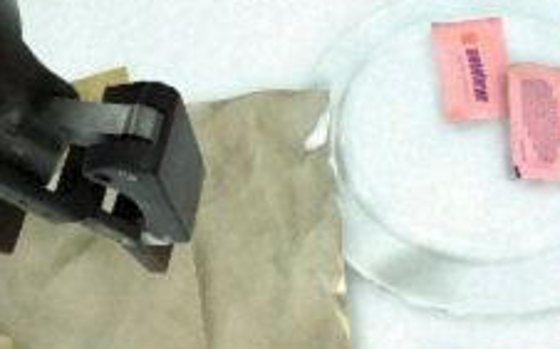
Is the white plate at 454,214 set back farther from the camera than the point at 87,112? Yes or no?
yes

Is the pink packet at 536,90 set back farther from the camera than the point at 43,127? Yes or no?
yes

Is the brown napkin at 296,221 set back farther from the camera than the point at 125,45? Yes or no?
no

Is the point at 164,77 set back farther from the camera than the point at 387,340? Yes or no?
yes

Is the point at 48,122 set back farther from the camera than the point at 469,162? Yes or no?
no

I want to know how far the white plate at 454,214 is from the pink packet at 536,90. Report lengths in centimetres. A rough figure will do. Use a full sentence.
Going straight from the white plate at 454,214 to the pink packet at 536,90 covers 7 cm.

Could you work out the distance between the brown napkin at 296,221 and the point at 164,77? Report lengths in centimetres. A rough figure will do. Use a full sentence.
The Euclidean distance from the brown napkin at 296,221 to the point at 164,77 measures 12 cm.

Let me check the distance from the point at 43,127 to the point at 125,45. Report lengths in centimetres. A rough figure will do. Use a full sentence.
From the point at 43,127 to the point at 125,45 it is 26 cm.

